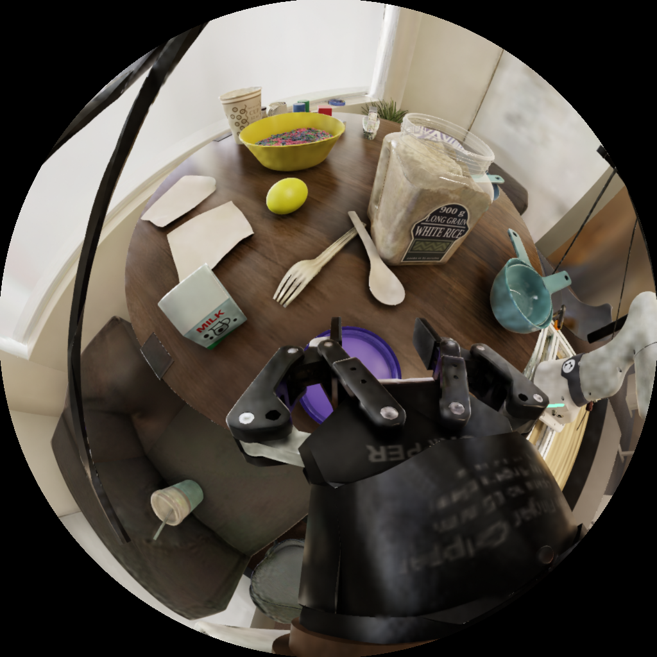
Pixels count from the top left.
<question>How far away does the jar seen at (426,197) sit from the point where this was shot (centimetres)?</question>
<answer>15.1 cm.</answer>
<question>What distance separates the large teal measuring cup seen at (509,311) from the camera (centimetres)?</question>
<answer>19.4 cm.</answer>
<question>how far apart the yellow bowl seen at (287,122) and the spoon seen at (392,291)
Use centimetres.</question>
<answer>39.3 cm.</answer>
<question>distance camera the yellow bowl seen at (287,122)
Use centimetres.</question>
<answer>30.6 cm.</answer>
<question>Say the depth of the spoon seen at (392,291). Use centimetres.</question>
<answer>23.6 cm.</answer>
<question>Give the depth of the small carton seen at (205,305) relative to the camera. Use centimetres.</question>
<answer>16.2 cm.</answer>
